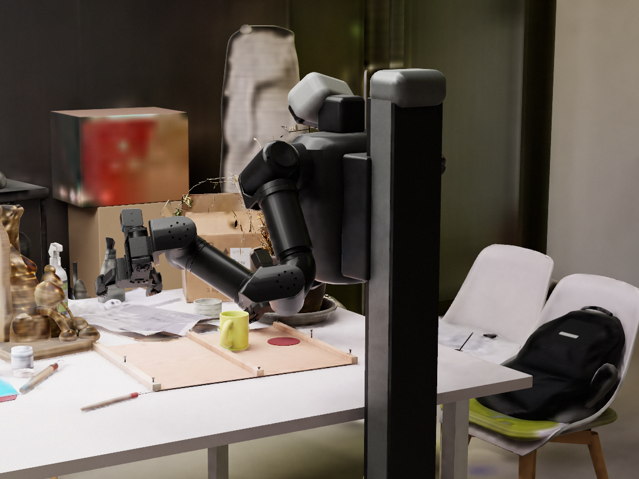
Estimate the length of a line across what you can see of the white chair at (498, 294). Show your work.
Real span: about 31.6 cm
Endpoints: (486, 330), (515, 246)
Apparent span = sqrt((515 - 486)^2 + (330 - 246)^2) = 89 px
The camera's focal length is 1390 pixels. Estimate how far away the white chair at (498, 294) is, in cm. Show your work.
Depth = focal length * real span / apparent span = 1390 * 31.6 / 89 = 493.5 cm
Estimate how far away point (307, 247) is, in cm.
301.0
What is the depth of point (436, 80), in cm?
302.7
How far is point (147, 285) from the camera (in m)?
3.137
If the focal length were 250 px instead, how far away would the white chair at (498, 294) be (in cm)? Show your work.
Depth = focal length * real span / apparent span = 250 * 31.6 / 89 = 88.8 cm
